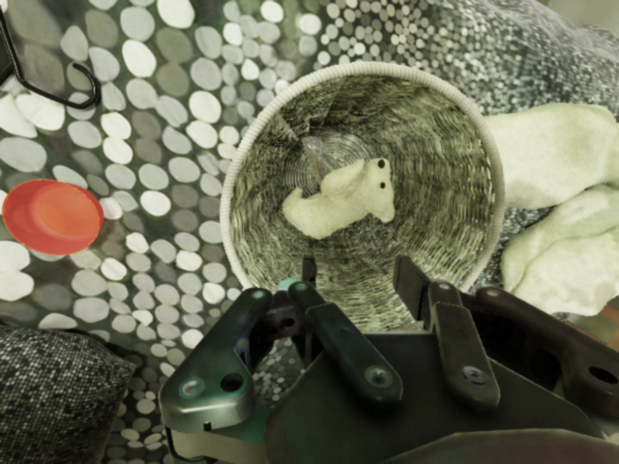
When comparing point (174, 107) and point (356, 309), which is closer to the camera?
point (356, 309)

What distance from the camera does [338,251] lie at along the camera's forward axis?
1.505ft

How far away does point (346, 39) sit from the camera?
1.426 feet

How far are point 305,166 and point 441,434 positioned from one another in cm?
47.3

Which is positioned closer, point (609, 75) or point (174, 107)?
point (174, 107)

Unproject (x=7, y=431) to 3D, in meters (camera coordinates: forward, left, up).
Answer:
(0.423, 0.469, -0.310)

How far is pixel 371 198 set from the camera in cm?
38.3

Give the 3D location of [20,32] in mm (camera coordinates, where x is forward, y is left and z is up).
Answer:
(350, 371, 257)

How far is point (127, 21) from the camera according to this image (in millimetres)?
367

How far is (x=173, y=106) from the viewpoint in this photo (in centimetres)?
40.2

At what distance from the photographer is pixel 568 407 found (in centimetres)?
6.9

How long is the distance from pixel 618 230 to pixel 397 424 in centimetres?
77.3

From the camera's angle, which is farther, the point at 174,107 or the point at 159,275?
the point at 159,275

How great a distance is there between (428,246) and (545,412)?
305 millimetres

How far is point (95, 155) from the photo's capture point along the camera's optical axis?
41.6 cm

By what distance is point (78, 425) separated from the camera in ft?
1.53

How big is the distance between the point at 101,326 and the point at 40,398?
0.417ft
